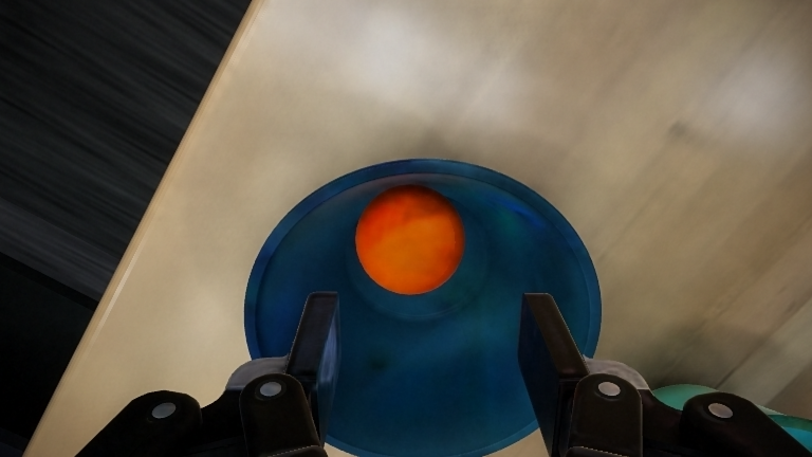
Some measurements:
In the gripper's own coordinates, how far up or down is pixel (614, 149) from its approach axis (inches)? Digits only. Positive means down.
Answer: -0.9
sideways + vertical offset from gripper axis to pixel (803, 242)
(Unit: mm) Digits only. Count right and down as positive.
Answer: [+161, +18]
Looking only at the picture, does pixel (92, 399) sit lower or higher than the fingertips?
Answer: Lower.
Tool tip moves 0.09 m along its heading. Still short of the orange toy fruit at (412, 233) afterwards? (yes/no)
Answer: No.
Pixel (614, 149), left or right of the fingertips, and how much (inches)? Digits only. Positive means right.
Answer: +3.0
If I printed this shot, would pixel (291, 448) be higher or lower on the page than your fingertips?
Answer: Lower.
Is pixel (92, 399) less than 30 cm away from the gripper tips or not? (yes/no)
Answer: Yes.
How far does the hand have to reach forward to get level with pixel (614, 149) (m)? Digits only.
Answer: 0.089
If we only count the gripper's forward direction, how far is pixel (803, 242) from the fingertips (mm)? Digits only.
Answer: 89
